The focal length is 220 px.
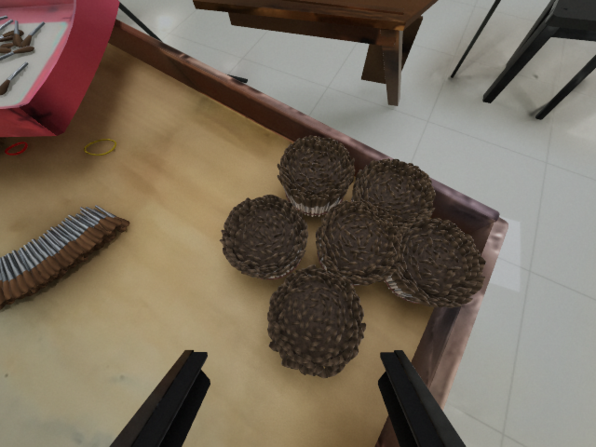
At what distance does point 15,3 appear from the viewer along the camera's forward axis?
0.31 m

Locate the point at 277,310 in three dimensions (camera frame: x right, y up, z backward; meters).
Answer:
(-0.013, -0.065, -0.167)

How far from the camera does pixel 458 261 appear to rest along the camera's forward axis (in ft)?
0.57

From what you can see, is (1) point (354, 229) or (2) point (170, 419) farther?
(1) point (354, 229)

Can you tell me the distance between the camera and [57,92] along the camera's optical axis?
8.72 inches

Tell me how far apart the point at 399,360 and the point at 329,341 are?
0.192 feet

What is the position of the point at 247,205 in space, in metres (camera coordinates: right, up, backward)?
(-0.043, 0.017, -0.200)

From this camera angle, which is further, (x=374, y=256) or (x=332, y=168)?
(x=332, y=168)

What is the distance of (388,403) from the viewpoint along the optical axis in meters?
0.10

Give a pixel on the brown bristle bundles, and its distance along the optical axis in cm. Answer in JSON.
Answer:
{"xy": [406, 192], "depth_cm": 19.7}

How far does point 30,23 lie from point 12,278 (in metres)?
0.32

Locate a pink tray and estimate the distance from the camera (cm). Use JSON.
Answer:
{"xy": [53, 101], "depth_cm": 22.0}

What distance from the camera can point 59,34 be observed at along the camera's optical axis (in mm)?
288

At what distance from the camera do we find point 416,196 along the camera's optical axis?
196 millimetres

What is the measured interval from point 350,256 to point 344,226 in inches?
1.00

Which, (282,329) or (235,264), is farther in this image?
(235,264)

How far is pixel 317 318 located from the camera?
16.4 cm

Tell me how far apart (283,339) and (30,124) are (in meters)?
0.30

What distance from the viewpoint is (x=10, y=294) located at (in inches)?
8.48
